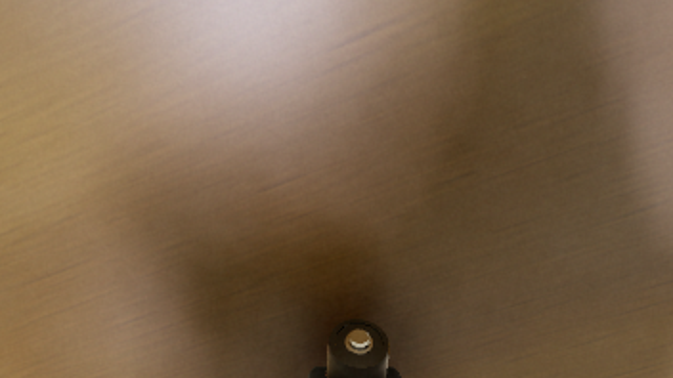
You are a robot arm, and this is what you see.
Q: The point at (647, 113) to the point at (410, 285), how far?
(A) 8.1 centimetres
(B) 2.9 centimetres
(C) 4.8 centimetres
(D) 1.7 centimetres
A: (C)
Q: The point at (410, 285) is it farther from camera than the point at (341, 54)?
(A) No
(B) Yes
A: (B)
Q: What's the depth of the point at (647, 113) in this frame?
(A) 9.6 centimetres
(B) 36.0 centimetres
(C) 4.9 centimetres
(D) 18.6 centimetres
A: (A)
Q: Which one is closer to the lens, the point at (465, 321) or the point at (651, 65), in this image?
(A) the point at (651, 65)
(B) the point at (465, 321)
A: (A)
Q: How distant is the point at (276, 42) from the point at (465, 321)?
(A) 14.2 centimetres
(B) 6.7 centimetres
A: (B)
Q: I want to know how far the point at (230, 153) is from the point at (341, 54).
(A) 1.2 centimetres
(B) 0.6 centimetres
(C) 2.4 centimetres
A: (C)
Q: What distance separates the point at (230, 153) from the camera?
(A) 18.9 centimetres
(B) 4.8 centimetres
(C) 2.5 centimetres
(D) 9.6 centimetres
A: (D)
